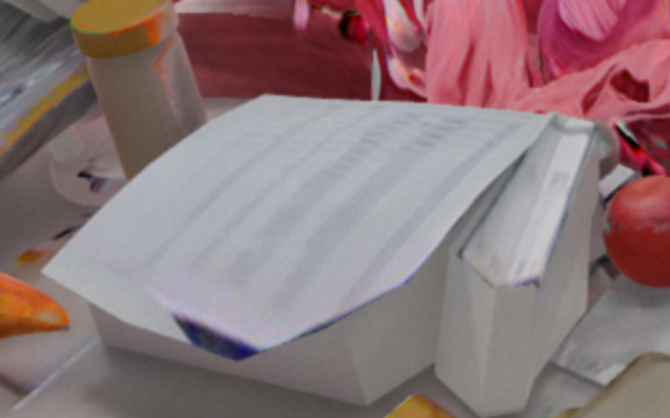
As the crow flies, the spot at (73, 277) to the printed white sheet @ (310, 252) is 5.2in.
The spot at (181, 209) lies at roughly 48.2in from the camera.
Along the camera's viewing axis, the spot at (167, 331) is 45.5in out.
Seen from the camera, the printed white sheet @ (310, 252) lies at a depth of 45.4in.
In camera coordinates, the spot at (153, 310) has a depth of 45.9in.
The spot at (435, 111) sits 48.6in from the camera.
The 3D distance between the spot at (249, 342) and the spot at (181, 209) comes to 4.6in.
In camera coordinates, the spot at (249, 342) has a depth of 44.5in.
